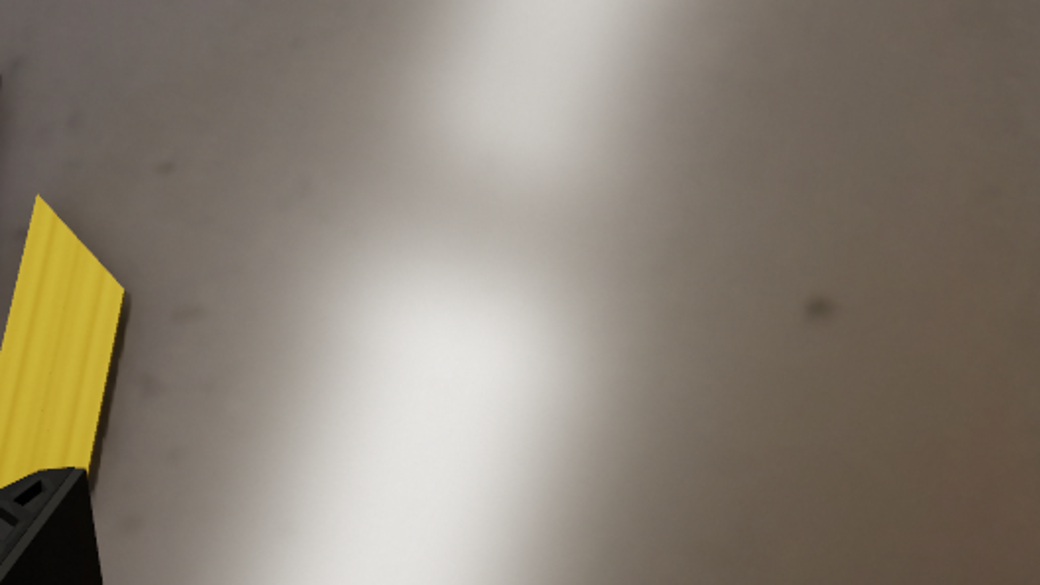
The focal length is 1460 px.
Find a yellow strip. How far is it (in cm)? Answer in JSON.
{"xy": [32, 383], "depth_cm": 28.5}
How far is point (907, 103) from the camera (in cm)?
31.5
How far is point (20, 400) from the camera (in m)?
0.284
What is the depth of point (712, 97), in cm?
31.5
